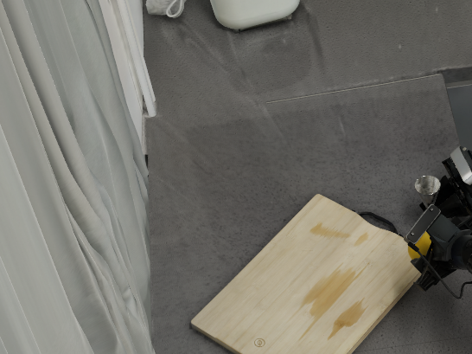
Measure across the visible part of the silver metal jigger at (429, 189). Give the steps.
Physical size ≈ 5.0 cm
Endpoints: (422, 176), (435, 200)
Size in the image = √((435 - 422)² + (200 - 176)²) = 27 px
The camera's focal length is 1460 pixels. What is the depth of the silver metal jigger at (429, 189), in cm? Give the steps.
Depth = focal length · physical size / size in the image = 1460 · 5.0 / 27 = 270.4 cm
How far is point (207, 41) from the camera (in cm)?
322.5
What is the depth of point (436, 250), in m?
2.43
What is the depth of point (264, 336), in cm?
262.2
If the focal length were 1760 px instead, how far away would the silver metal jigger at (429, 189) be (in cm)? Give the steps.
Depth = focal length · physical size / size in the image = 1760 · 5.0 / 27 = 325.9 cm
